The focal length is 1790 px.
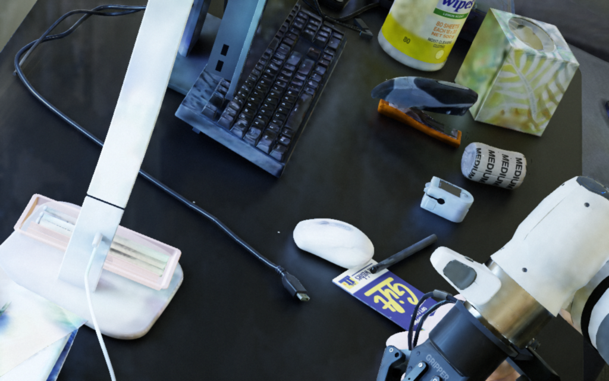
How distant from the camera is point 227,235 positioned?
6.805ft

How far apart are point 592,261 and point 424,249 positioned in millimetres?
484

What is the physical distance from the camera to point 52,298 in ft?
5.991

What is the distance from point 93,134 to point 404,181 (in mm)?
439

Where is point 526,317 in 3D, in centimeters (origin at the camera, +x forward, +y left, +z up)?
(175.6, -21.8, -12.4)

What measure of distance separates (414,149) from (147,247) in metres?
0.595

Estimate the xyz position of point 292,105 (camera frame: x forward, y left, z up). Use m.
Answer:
(2.341, 0.016, 0.111)

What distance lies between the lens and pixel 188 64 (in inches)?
93.32

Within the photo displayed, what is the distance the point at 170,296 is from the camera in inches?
75.35

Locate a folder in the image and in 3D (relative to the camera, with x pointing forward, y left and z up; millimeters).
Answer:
(34,372), at (1650, 249, -168)

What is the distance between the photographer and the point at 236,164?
2.218 m

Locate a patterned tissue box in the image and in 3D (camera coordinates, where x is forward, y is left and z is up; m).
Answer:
(518, 71), at (2.548, -0.304, 0.169)

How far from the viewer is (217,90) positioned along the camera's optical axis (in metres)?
2.261

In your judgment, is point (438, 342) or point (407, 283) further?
point (407, 283)

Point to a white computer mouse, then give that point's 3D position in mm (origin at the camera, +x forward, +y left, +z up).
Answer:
(332, 239), at (2094, -32, -57)

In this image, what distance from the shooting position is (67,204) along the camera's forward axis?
6.500 ft

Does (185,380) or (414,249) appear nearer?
(185,380)

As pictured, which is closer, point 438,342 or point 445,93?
point 438,342

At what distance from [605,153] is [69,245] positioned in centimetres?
178.4

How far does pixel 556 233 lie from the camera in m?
1.751
